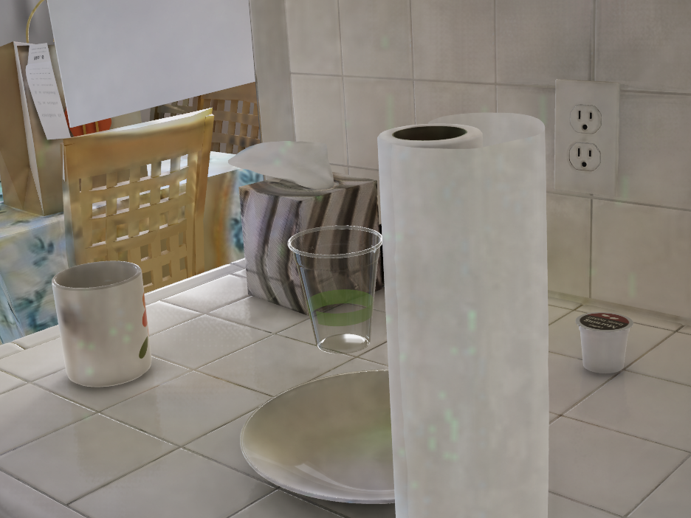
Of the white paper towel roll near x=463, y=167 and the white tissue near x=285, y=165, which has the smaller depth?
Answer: the white paper towel roll
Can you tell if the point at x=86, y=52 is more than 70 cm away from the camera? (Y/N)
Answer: Y
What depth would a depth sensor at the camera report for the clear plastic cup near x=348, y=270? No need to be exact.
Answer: 96 cm
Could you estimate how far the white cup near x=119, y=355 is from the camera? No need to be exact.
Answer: 95 cm
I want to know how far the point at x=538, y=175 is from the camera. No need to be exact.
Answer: 57 cm
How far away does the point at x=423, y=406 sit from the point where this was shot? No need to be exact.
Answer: 59 cm
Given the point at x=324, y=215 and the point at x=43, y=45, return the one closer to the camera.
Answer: the point at x=324, y=215
